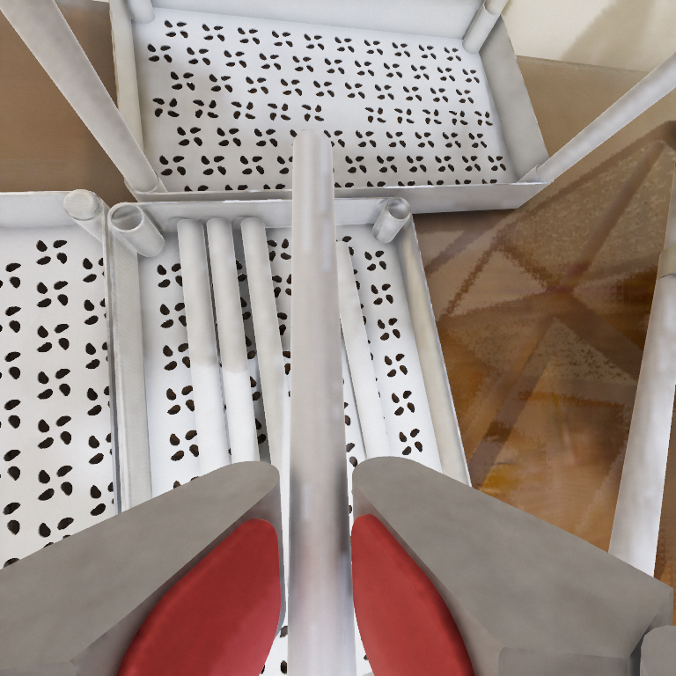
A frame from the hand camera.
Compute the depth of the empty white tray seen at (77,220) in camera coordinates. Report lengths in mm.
160 mm or so.
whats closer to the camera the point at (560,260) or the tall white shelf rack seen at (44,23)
the tall white shelf rack seen at (44,23)
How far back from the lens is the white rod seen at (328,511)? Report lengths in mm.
Around 69 mm.
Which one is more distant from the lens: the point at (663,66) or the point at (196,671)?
The point at (663,66), I'd say.
